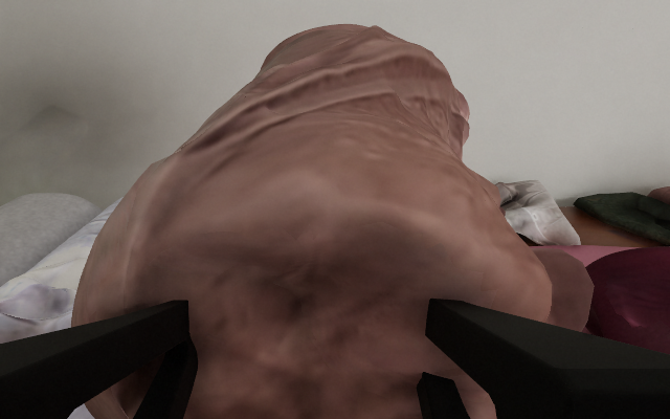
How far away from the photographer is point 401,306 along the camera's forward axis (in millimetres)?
102

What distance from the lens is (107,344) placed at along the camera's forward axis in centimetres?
7.5

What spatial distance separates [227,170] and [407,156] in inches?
1.63

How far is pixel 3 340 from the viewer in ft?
0.859

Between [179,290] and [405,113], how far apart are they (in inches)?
3.39

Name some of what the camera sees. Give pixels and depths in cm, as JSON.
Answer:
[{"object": "dark green towel", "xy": [643, 221], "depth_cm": 63.6}]

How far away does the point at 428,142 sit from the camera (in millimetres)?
107

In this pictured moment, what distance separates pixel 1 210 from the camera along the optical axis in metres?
0.485

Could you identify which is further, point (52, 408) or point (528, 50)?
point (528, 50)

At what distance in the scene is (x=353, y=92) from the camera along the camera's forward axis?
13.0 cm

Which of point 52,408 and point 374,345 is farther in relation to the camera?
point 374,345

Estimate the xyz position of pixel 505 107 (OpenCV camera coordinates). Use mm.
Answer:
(260, -156, 661)

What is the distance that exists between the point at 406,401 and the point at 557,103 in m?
0.673

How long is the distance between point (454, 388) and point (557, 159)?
696 mm

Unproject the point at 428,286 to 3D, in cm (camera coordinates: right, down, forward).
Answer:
(2.1, 1.7, 9.6)

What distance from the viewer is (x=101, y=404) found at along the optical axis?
12.4 centimetres

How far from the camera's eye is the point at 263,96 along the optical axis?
0.115 meters

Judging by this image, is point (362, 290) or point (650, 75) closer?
point (362, 290)
